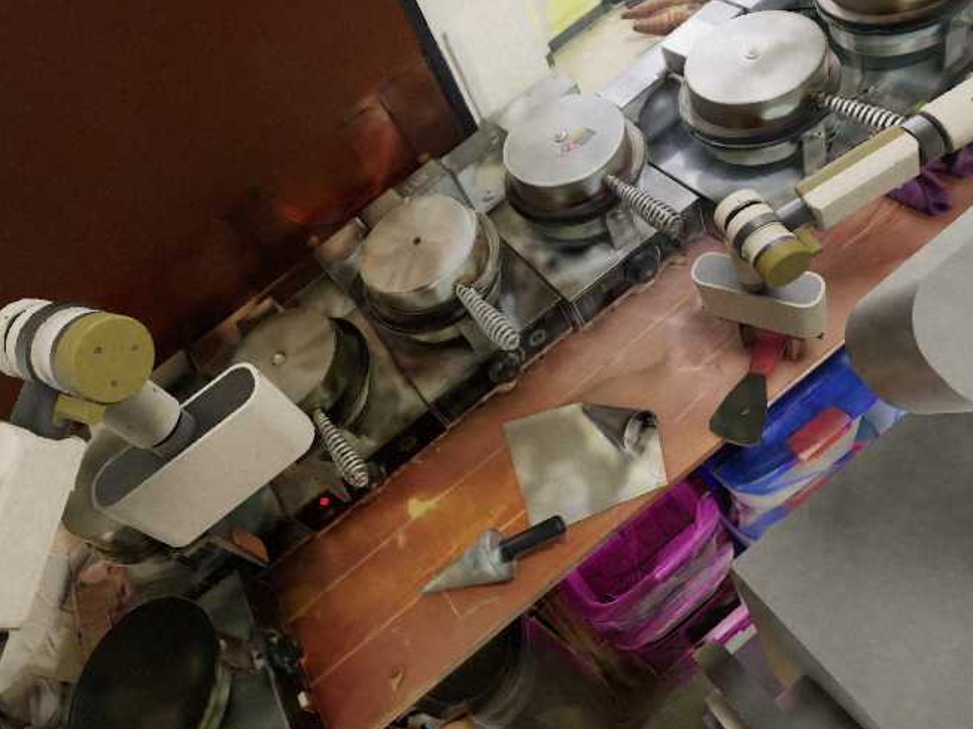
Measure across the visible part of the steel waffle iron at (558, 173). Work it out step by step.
True size ≈ 34.3 cm
Opposite edges: (503, 110), (651, 280)
Size in the image = √((651 − 503)² + (280 − 110)²) = 225 px
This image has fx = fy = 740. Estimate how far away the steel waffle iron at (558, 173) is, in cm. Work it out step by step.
Distance from the camera = focal length × true size ÷ size in the image = 740 × 34.3 ÷ 225 = 112.8 cm
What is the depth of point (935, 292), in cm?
19.8
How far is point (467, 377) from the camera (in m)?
1.089
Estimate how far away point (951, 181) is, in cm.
107.0
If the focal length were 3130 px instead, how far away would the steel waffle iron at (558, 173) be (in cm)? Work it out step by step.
Distance from the camera = focal length × true size ÷ size in the image = 3130 × 34.3 ÷ 225 = 477.2 cm
